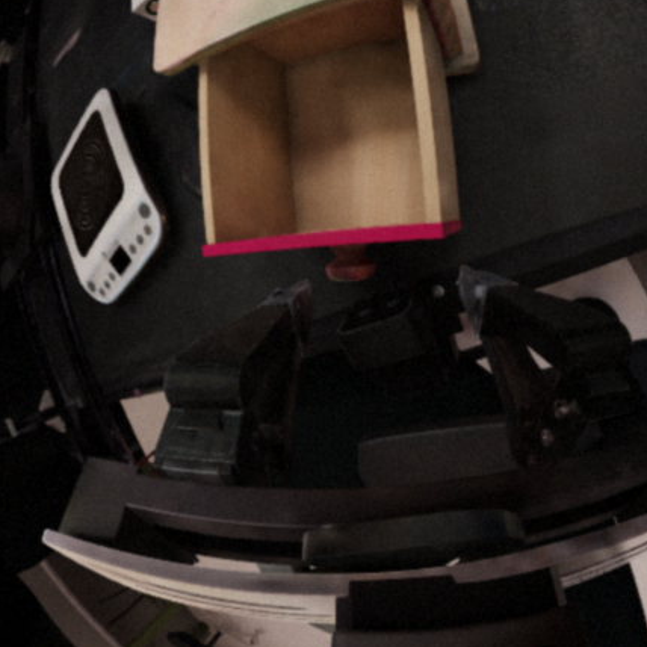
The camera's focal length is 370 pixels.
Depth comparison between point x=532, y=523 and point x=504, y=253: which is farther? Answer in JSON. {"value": "point x=504, y=253"}
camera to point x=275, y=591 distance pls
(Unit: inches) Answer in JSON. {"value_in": 1.5}
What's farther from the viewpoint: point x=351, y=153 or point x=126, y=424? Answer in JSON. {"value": "point x=126, y=424"}
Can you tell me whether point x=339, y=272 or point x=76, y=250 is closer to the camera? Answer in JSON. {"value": "point x=339, y=272"}
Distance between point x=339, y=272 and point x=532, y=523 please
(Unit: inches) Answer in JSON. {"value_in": 5.2}
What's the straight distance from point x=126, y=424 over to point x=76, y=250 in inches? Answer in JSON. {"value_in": 17.2}
